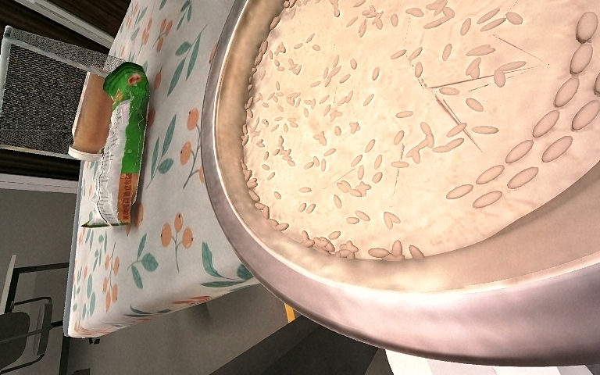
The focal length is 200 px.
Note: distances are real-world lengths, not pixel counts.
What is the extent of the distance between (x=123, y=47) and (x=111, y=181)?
0.370 meters

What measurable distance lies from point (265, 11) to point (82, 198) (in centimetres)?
58.5

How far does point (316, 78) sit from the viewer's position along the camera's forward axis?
0.075 m

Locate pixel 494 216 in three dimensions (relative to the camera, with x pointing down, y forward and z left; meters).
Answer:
(0.006, 0.044, -0.042)

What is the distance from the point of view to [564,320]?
2.5 centimetres

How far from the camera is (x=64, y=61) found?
0.278 metres

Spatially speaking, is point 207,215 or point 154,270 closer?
point 207,215

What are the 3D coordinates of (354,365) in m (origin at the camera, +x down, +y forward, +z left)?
(0.396, 0.452, -0.121)

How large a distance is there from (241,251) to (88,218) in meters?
0.491

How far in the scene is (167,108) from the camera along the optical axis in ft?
0.736

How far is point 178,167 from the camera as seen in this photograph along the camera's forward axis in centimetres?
18.8

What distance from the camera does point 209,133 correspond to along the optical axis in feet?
0.271

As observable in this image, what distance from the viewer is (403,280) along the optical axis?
39mm

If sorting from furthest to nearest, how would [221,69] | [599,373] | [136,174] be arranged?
[599,373]
[136,174]
[221,69]

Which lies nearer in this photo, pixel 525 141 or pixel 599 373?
pixel 525 141

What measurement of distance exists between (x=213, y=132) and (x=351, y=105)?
0.054 metres

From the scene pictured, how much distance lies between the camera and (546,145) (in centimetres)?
4.1
